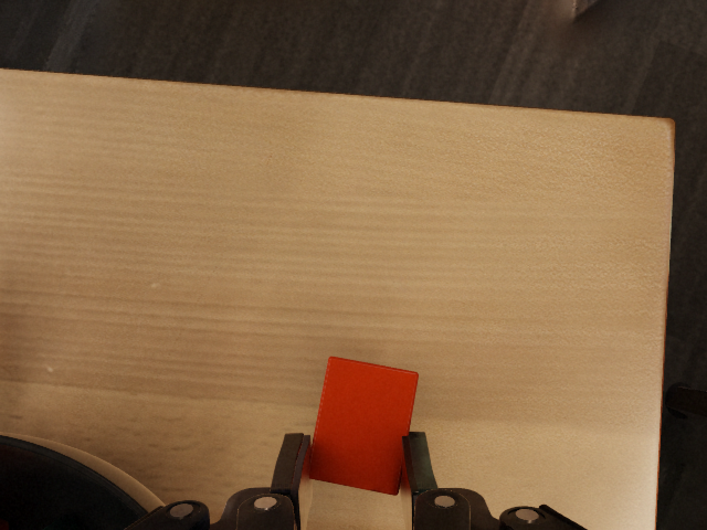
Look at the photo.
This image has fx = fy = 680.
| pixel (165, 529) → the orange-red block at (347, 436) length | 64 millimetres. |
| the orange-red block at (347, 436) distance from lens | 200 millimetres. |
| depth of pixel (95, 315) | 265 millimetres. |
| real distance pixel (167, 316) to pixel (356, 157) | 96 millimetres. |
| range to pixel (129, 169) | 269 millimetres. |
| depth of pixel (356, 157) | 268 millimetres. |
| pixel (165, 529) distance from viewpoint | 151 millimetres. |
| distance from pixel (95, 315) to pixel (323, 243) | 92 millimetres. |
